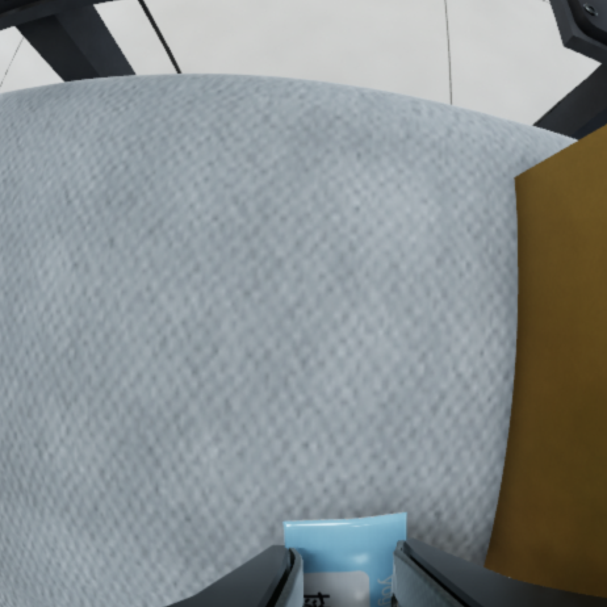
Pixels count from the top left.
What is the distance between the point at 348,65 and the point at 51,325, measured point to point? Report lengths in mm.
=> 530 mm
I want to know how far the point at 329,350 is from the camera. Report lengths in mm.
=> 130 mm
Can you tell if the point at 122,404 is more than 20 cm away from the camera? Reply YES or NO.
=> NO
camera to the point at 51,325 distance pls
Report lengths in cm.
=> 13.3 cm
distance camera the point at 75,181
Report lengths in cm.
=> 13.8 cm
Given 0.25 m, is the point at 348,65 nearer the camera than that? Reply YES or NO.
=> NO
